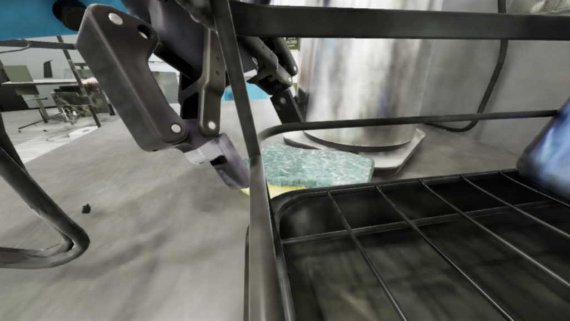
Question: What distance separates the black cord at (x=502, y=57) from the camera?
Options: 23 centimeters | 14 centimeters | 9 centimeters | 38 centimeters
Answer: 23 centimeters

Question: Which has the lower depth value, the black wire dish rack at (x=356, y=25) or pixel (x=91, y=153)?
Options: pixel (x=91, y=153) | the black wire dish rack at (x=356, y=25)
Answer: the black wire dish rack at (x=356, y=25)

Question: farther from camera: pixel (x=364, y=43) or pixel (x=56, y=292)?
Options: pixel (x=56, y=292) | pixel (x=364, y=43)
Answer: pixel (x=364, y=43)

